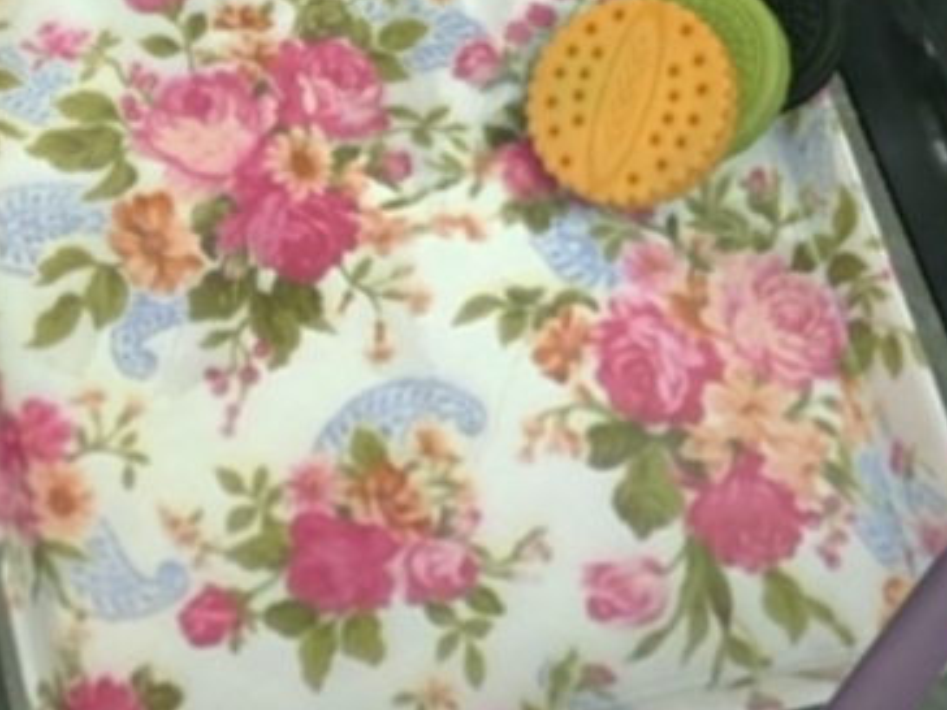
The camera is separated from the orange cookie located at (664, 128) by 70.9 centimetres.
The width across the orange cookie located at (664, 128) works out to 5.0 centimetres.
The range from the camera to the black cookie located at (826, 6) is 72.5 centimetres.
